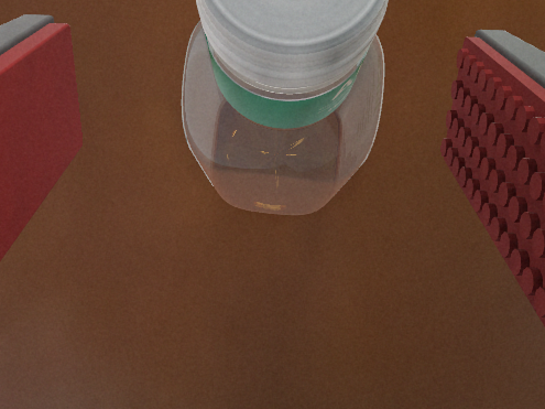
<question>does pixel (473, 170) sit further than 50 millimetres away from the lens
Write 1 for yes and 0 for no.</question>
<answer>1</answer>
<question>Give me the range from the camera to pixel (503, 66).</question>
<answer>83 millimetres.</answer>
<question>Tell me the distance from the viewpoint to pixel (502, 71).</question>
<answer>83 millimetres.</answer>
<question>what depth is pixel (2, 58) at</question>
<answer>78 millimetres.</answer>
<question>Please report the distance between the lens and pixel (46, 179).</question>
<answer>90 millimetres.</answer>
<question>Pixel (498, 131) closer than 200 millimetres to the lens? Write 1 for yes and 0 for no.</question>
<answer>1</answer>
